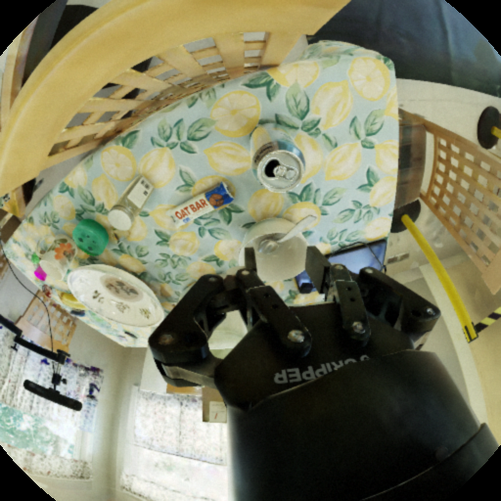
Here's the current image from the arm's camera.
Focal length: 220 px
[request] Advance the TCP 5.6 centimeters along its approach direction: would it remain short of the drink can at 280,158?
[reply] yes
[request] Which is closer to the gripper's jaws: the silver spoon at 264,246, or the snack bar at 206,201?
[reply] the snack bar
[request] Okay so which is closer to the fingers, the point at 200,253 or the point at 151,48?
[reply] the point at 151,48
[request] Would the gripper still be short of the point at 387,141 after advancing 50 centimeters in the direction it points?
[reply] no
[request] How far above or below the gripper's pointing line does the drink can at 280,158 sit in the in-hand camera? Answer in cm.
[reply] 7.7 centimeters up
[request] need to line up on the point at 387,141, how much each way
Answer in cm.
[reply] 23.5 centimeters to the right / 13.2 centimeters up
[request] what sideways move puts the gripper in line with the drink can at 280,158? Answer in cm.
[reply] 1.6 centimeters to the right
